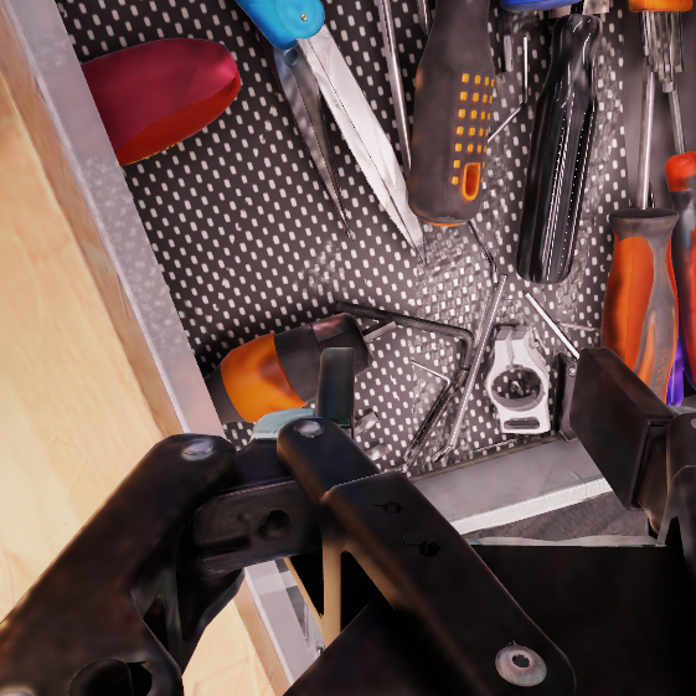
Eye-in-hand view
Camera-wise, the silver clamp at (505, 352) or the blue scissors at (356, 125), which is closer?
the blue scissors
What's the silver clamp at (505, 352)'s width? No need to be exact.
Around 0.03 m across.
